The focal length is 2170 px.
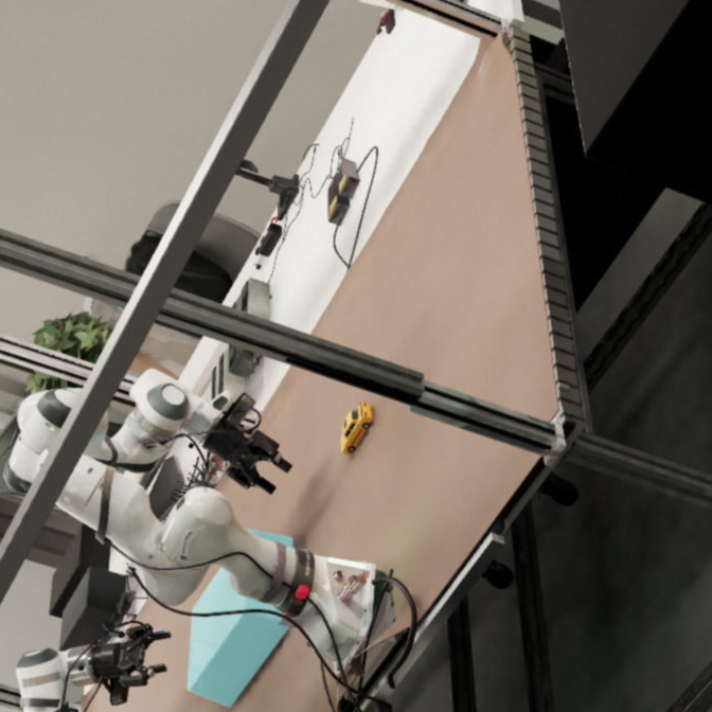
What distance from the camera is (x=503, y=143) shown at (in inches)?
163.21

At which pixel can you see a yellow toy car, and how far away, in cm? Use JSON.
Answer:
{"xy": [354, 419], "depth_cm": 433.4}

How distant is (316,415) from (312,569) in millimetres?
800

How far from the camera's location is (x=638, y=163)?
3.929 metres

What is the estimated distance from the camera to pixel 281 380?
196.94 inches

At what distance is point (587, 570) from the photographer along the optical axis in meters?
4.953

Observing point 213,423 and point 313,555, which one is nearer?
point 313,555

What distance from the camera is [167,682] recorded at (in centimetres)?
508.8

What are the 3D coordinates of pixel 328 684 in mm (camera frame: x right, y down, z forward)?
(-51, 620, 4091)

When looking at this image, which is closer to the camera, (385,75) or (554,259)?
(554,259)

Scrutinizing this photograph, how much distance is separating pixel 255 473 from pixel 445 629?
131.9 centimetres

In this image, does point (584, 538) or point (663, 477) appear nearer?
point (663, 477)

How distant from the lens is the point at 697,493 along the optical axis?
3619mm

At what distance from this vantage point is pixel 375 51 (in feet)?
17.047

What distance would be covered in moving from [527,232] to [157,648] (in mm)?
1838

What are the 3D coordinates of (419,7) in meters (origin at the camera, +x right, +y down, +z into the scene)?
(0.124, -0.687, 4.296)

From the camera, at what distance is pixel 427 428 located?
13.253 feet

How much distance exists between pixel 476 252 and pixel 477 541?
0.674m
